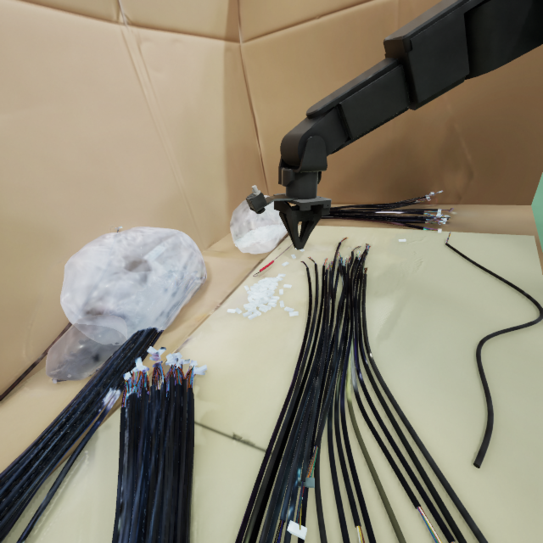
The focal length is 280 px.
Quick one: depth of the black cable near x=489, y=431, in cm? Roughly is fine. Approximately 25 cm
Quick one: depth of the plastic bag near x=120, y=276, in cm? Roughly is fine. Approximately 39 cm
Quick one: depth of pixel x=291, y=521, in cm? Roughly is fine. Approximately 21 cm
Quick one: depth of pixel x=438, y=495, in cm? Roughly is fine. Approximately 21 cm
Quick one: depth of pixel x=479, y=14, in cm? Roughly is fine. Approximately 37 cm
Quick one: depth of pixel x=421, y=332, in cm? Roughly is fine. Approximately 37 cm
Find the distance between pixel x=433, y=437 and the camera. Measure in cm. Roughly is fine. Approximately 25 cm
